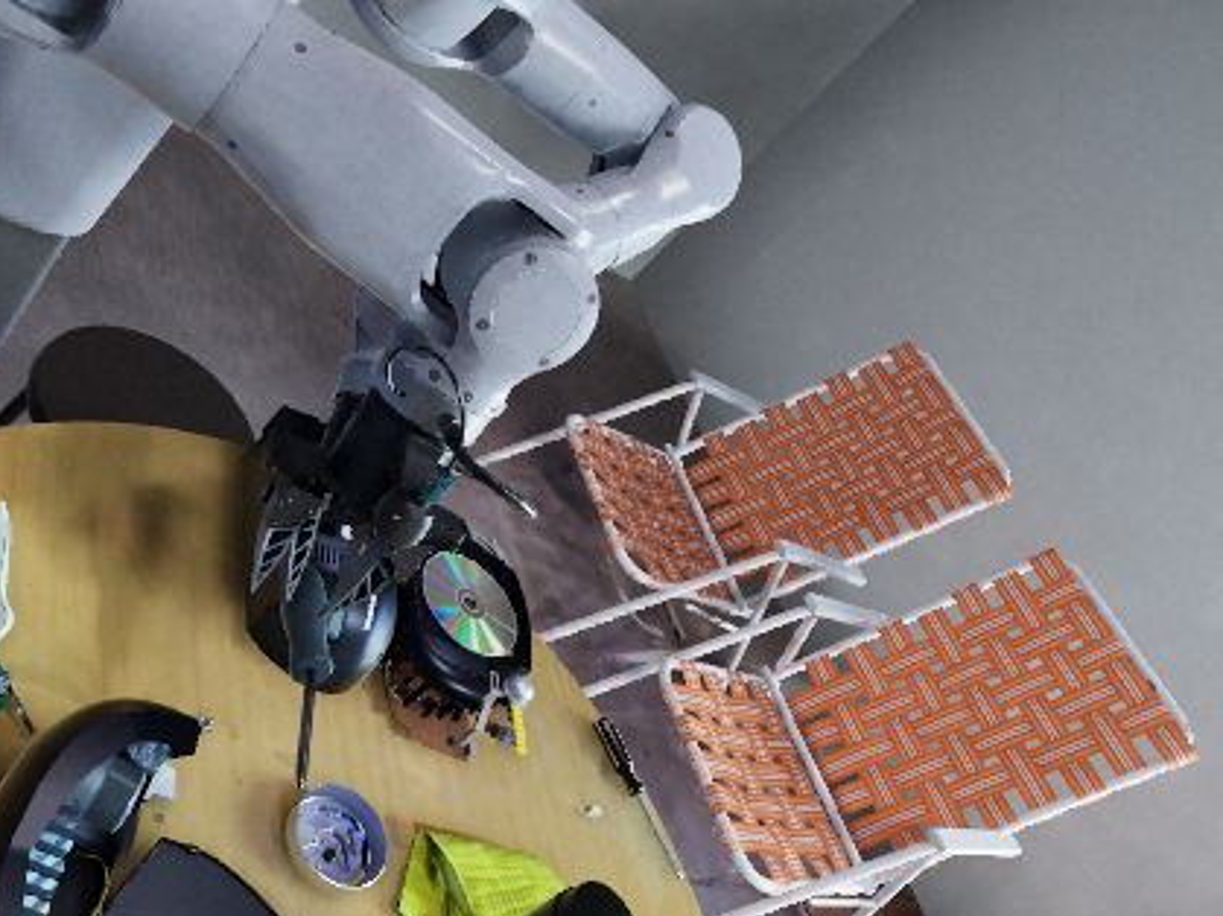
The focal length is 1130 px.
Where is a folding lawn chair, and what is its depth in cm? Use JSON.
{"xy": [953, 748], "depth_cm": 225.9}
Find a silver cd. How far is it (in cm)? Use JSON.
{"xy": [450, 593], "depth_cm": 110.9}
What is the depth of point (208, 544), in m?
1.036
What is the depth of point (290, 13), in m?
0.572
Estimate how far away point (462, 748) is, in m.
1.076
